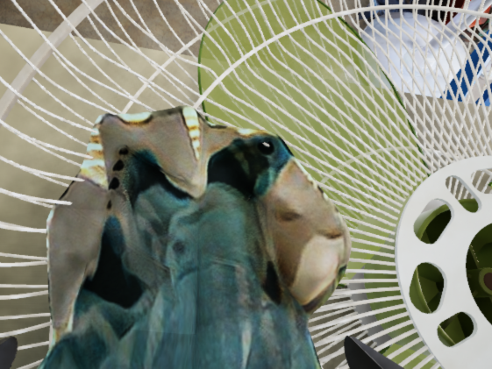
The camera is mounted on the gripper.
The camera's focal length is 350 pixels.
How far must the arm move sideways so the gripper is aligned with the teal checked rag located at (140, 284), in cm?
left 1.4 cm
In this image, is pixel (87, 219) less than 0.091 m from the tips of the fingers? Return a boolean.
true
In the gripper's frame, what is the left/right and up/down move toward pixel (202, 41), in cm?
right 0.2 cm, up 10.9 cm
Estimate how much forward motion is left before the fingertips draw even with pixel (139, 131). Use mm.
46 mm
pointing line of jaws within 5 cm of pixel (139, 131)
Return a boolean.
false
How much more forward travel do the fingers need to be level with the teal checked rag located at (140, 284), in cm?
1.0 cm
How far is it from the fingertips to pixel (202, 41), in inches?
5.8 in
